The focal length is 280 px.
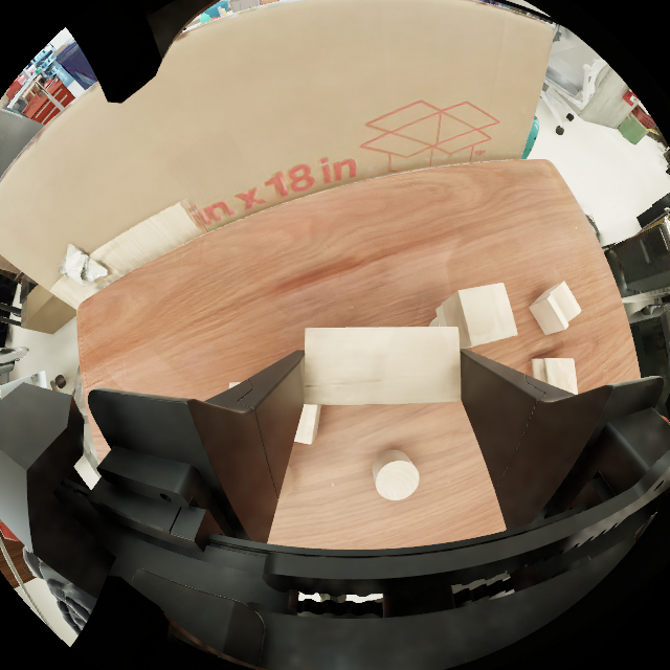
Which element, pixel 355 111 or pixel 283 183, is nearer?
pixel 355 111

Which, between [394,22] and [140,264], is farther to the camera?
[140,264]

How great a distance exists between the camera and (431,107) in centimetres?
18.4

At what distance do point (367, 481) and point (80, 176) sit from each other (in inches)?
13.39

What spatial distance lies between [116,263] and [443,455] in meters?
0.36

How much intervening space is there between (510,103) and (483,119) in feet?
0.13

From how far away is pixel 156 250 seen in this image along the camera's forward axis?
244 mm

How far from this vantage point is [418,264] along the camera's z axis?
212 millimetres

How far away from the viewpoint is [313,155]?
0.694ft

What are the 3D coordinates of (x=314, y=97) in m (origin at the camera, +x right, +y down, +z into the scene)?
(-0.016, -0.181, 0.161)

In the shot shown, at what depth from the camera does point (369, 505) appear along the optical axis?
18.7 centimetres

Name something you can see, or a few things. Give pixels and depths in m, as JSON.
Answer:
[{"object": "crumpled wrapper", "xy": [86, 271], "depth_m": 0.221}, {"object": "small wooden cylinder", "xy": [398, 471], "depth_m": 0.162}, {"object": "wooden cube block", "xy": [487, 321], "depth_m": 0.129}, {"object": "wooden flat block", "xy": [337, 359], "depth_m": 0.105}]

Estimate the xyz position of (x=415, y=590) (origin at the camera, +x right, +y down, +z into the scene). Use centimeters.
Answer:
(1.1, 3.6, 2.7)

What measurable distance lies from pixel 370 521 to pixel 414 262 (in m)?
0.21

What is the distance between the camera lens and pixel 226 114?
0.15 metres

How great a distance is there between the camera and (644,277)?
57.8 centimetres

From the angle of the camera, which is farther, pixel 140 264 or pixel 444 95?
pixel 140 264

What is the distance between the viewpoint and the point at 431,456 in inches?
7.47
